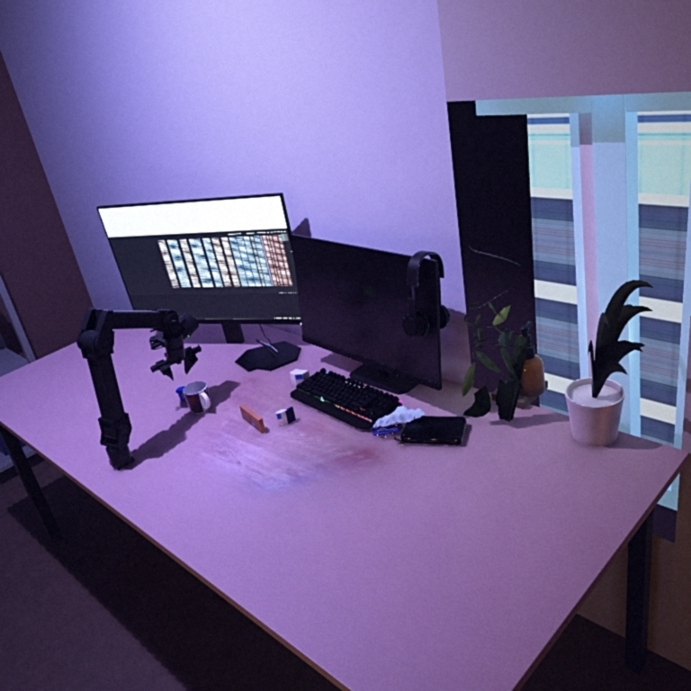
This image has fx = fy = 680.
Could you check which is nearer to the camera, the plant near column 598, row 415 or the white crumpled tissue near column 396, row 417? plant
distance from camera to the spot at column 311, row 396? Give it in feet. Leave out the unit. 6.9
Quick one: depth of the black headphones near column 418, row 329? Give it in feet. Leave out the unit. 5.8
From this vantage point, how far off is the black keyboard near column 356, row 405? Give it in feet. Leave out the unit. 6.5
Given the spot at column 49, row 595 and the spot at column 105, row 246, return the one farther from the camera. spot at column 105, row 246
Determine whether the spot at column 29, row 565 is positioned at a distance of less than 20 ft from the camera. Yes
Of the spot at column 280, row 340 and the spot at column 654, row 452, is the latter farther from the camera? No
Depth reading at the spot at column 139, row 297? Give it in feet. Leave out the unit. 8.4
